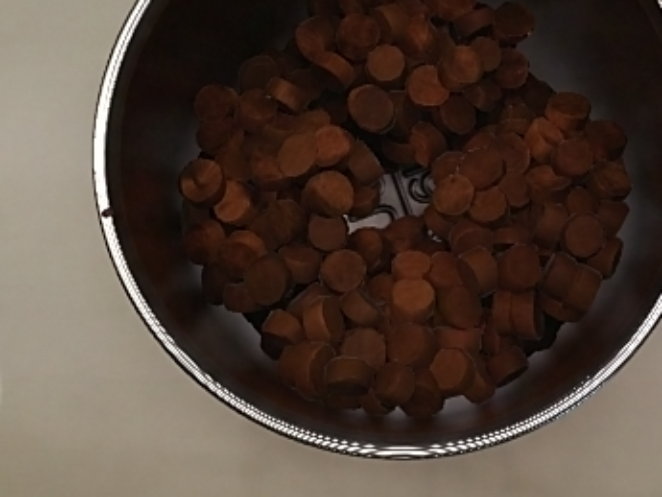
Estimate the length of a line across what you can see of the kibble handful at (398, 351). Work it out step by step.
Real size: about 2.9 cm
Edge pixels: (322, 266), (444, 402)
Size in pixels = sqrt((444 - 322)^2 + (402 - 266)^2) = 183 px
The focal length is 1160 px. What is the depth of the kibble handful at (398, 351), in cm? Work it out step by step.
Depth = focal length * real size / size in pixels = 1160 * 2.9 / 183 = 18.4 cm
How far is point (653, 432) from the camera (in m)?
0.224
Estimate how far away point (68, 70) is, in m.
0.239
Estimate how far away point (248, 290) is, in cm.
18.5
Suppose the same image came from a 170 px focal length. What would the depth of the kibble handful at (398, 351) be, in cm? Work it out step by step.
Depth = focal length * real size / size in pixels = 170 * 2.9 / 183 = 2.7 cm
